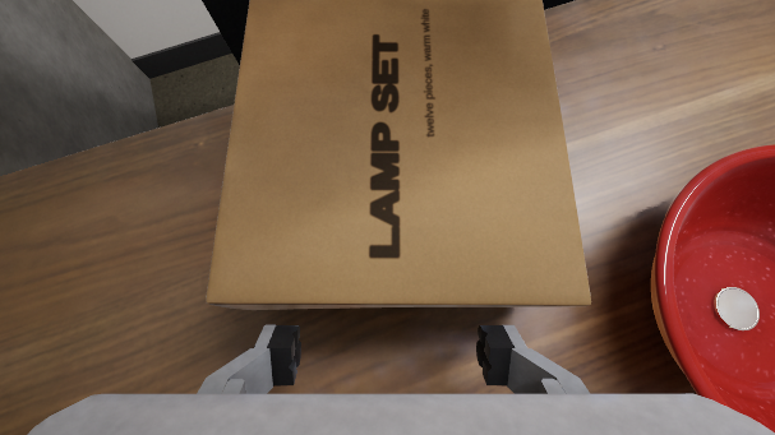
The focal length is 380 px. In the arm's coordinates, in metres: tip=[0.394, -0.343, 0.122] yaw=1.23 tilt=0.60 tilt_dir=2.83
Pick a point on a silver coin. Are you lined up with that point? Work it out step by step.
Silver coin: pixel (736, 302)
Spot straight below the gripper: (387, 331)
Gap right in the picture ≈ 0.203 m
Gap up in the picture ≈ 0.015 m
Picture right, in the arm's axes = (cos(yaw), sin(yaw)) = (cos(1.23), sin(1.23)) = (0.334, 0.942)
Picture up, in the arm's axes = (-sin(yaw), cos(yaw)) = (-0.942, 0.334)
Move = gap right * picture right + gap up * picture up = 0.203 * (0.334, 0.942) + 0.015 * (-0.942, 0.334) = (0.054, 0.196) m
Goal = tip + move = (0.394, -0.343) + (0.054, 0.196) = (0.448, -0.147) m
Length of the move = sqrt(0.054^2 + 0.196^2) = 0.203 m
Lined up (within 0.02 m)? 0.203 >= 0.02, so no
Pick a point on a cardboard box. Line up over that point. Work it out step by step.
Cardboard box: pixel (464, 134)
Spot straight below the gripper: (387, 331)
Gap right in the picture ≈ 0.034 m
Gap up in the picture ≈ 0.084 m
Picture right, in the arm's axes = (cos(yaw), sin(yaw)) = (cos(1.23), sin(1.23)) = (0.334, 0.942)
Picture up, in the arm's axes = (-sin(yaw), cos(yaw)) = (-0.942, 0.334)
Move = gap right * picture right + gap up * picture up = 0.034 * (0.334, 0.942) + 0.084 * (-0.942, 0.334) = (-0.068, 0.060) m
Goal = tip + move = (0.394, -0.343) + (-0.068, 0.060) = (0.326, -0.283) m
Length of the move = sqrt((-0.068)^2 + 0.060^2) = 0.091 m
Lined up before moving (within 0.02 m)? 0.091 >= 0.02, so no
